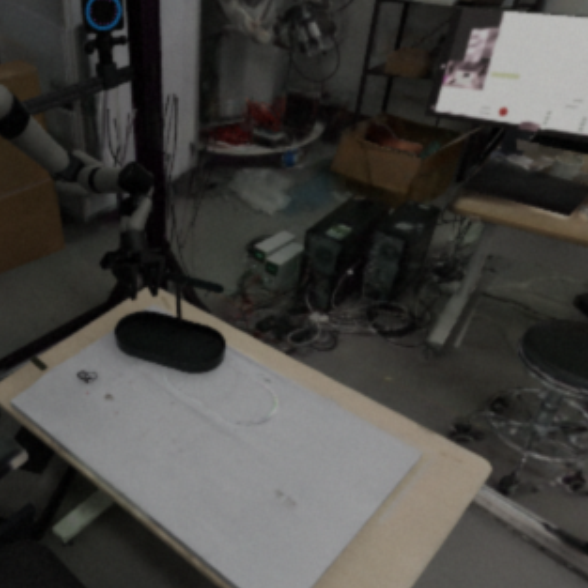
the stool at (562, 357) or the black peg stand at (175, 346) farther away: the stool
pixel (560, 179) or pixel (299, 406) farther away: pixel (560, 179)
pixel (572, 434) or pixel (55, 209) farther away: pixel (55, 209)
